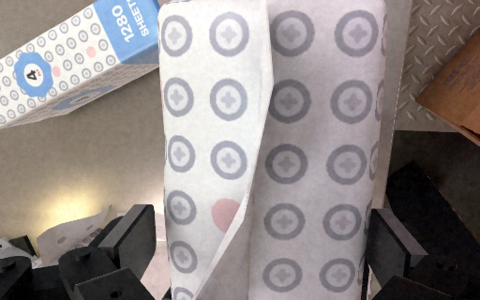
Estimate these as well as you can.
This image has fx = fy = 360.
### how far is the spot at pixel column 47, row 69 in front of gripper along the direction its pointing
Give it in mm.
roughly 338 millimetres

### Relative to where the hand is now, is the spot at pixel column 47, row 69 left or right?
left

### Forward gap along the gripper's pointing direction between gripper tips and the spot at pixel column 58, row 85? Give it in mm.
roughly 335 millimetres

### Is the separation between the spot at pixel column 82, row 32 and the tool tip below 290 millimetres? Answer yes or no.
no

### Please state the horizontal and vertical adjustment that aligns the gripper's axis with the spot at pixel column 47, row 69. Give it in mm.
left: 284 millimetres / up: 53 millimetres

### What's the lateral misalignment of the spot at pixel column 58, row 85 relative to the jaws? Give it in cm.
left: 27.0 centimetres

